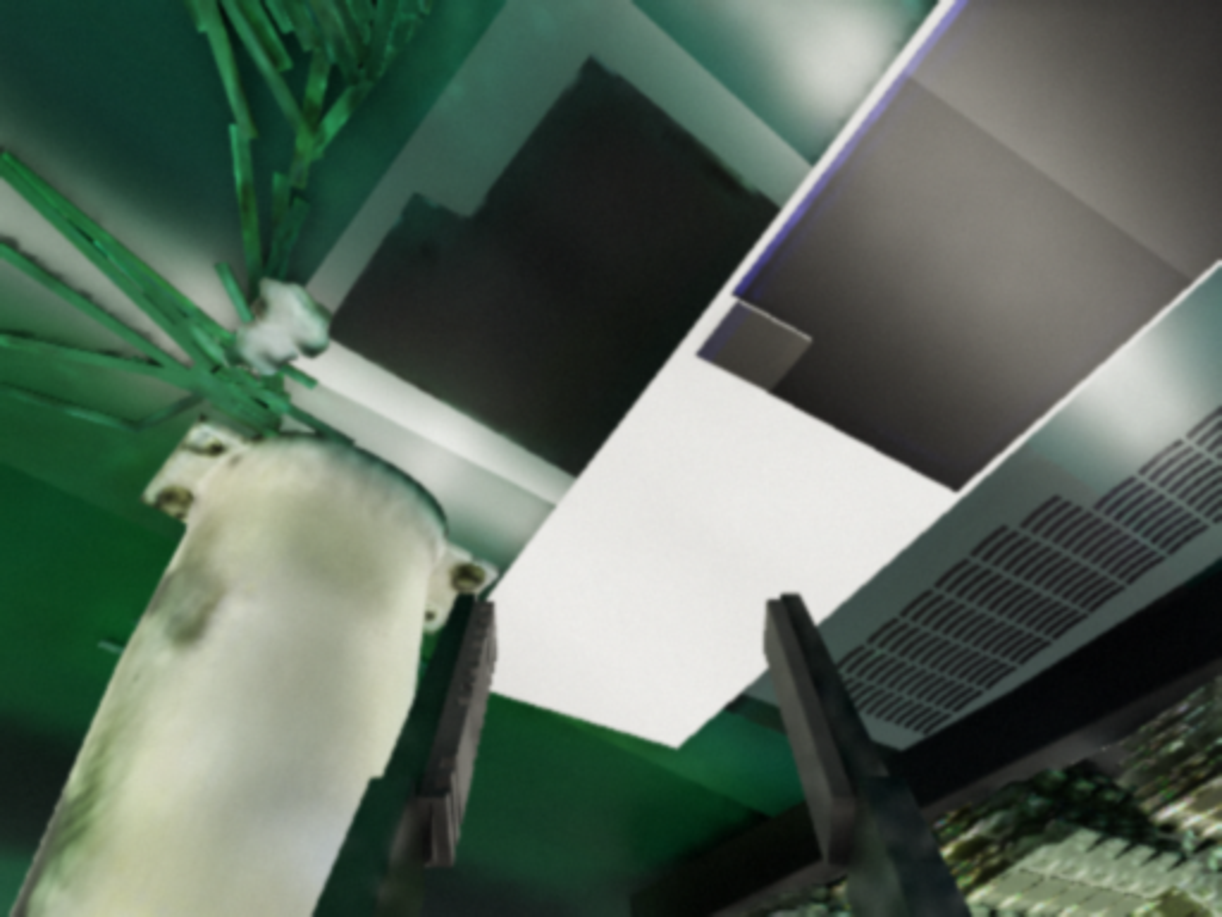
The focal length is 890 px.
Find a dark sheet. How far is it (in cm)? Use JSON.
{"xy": [612, 130], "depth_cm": 19.7}
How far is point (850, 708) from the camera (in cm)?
13.5
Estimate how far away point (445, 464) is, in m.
0.258
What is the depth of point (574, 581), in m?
0.291
